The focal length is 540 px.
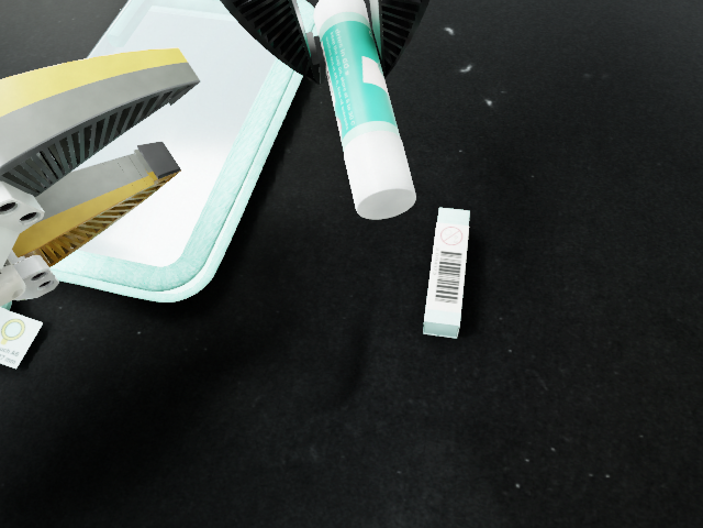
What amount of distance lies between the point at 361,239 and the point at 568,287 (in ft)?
0.326

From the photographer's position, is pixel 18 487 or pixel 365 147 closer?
pixel 365 147

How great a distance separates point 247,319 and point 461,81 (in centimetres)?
18.3

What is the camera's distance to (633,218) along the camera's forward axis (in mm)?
255

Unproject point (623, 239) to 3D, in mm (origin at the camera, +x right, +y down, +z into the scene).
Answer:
(130, -12, 250)

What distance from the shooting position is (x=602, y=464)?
204 mm

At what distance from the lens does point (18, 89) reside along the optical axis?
14.1cm

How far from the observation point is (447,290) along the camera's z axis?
9.02 inches

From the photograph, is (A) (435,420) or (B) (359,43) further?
(A) (435,420)

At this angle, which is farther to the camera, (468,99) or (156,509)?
(468,99)

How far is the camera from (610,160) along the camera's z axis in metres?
0.274

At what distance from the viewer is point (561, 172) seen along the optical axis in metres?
0.272

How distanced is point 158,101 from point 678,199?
24.0cm

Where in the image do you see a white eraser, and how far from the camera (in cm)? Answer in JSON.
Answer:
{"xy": [449, 274], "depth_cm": 23.3}

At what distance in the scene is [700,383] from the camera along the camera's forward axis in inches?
8.46

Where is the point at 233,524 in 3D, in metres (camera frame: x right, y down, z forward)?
(-0.045, 0.099, 0.206)

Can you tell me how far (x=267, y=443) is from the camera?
22.0cm

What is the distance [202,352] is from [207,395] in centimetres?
2.0
